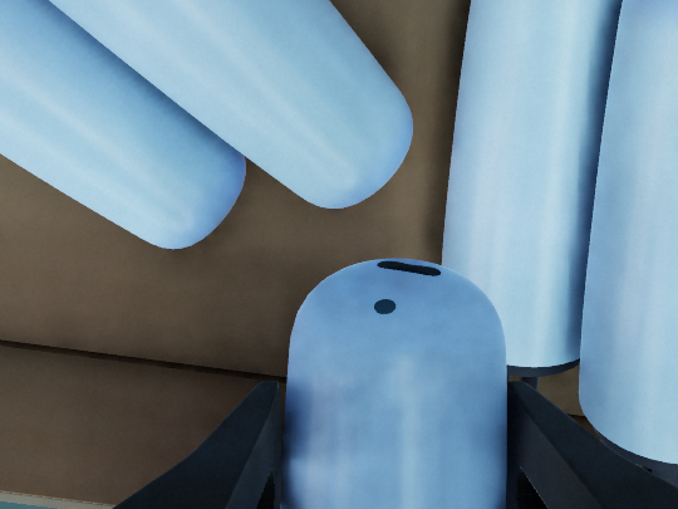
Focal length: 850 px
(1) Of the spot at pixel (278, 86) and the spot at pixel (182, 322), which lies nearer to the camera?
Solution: the spot at pixel (278, 86)
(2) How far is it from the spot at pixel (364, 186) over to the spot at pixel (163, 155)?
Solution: 1.7 inches
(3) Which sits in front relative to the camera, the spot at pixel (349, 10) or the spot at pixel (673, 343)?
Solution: the spot at pixel (673, 343)
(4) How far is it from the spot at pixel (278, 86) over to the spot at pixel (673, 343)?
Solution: 3.4 inches
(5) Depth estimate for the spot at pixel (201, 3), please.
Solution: 6.0 inches
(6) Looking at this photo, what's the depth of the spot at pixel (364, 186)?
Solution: 7.0 inches
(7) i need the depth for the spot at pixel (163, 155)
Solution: 7.0 inches
